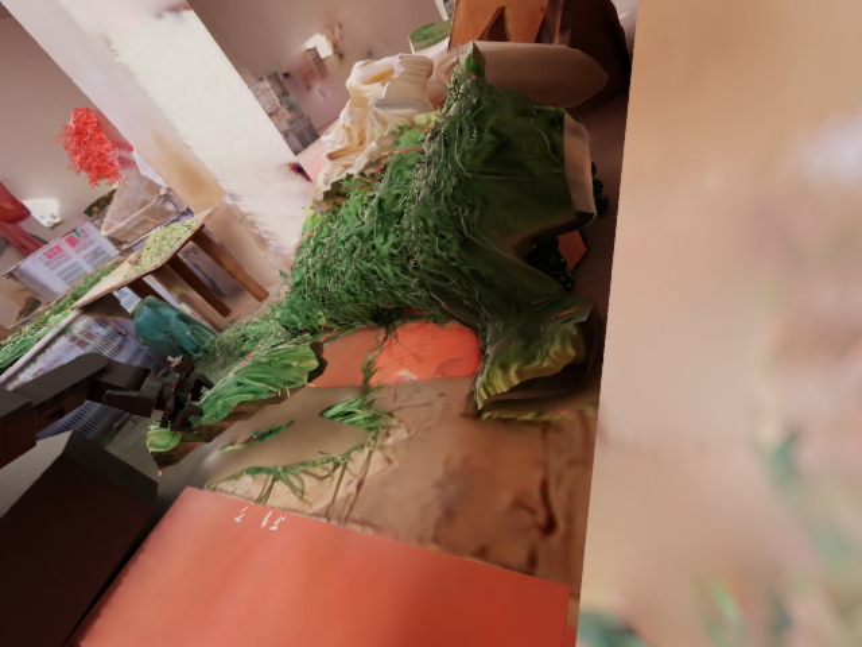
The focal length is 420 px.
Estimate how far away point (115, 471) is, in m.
0.85
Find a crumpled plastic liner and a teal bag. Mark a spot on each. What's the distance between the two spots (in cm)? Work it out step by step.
Crumpled plastic liner: at (398, 99), depth ≈ 100.1 cm
Teal bag: at (150, 313), depth ≈ 140.6 cm
Offset in the image plane ≈ 100.1 cm
Depth offset = 140.6 − 100.1 = 40.5 cm
Straight-line distance = √(offset in the image plane² + depth offset²) = √(100.1² + 40.5²) = 108.0 cm
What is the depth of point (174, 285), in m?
1.39
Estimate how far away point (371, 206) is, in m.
0.95
